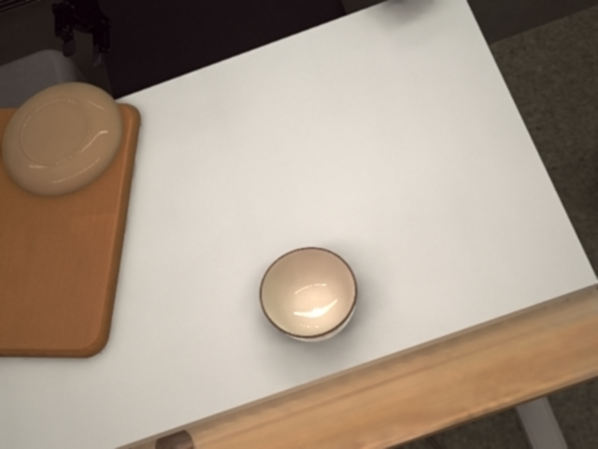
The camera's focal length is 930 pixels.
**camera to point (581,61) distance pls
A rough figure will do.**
It's roughly 195cm from the lens.

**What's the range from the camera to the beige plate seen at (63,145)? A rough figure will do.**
That's 128cm.

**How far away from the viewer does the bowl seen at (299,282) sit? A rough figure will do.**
116cm or so.

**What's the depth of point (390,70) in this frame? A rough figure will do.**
I'd say 127cm.

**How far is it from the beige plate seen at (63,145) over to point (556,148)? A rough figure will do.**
Roughly 104cm.

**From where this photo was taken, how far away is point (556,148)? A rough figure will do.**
Its depth is about 188cm.

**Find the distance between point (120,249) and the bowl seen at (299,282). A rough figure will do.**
Roughly 25cm.

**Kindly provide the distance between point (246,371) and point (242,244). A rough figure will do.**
That's roughly 17cm.

